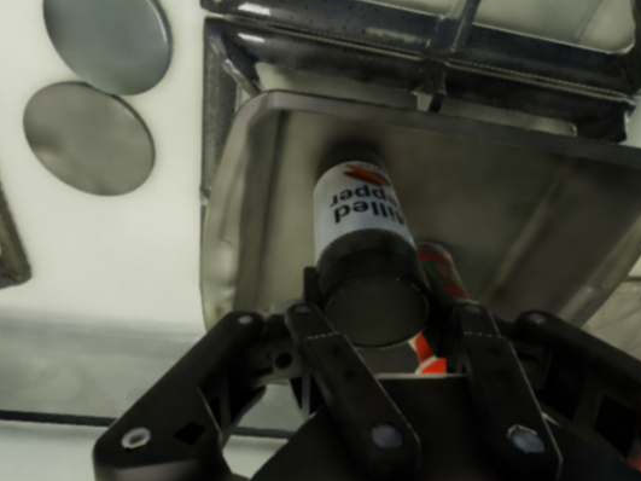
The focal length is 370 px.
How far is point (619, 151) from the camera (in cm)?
16.6
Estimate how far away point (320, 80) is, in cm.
25.2
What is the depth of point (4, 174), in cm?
26.1
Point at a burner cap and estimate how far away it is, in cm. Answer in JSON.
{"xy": [83, 150], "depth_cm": 24.3}
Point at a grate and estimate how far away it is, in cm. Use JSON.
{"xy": [232, 48], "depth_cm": 19.7}
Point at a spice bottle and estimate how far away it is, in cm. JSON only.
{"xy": [347, 202], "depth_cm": 16.8}
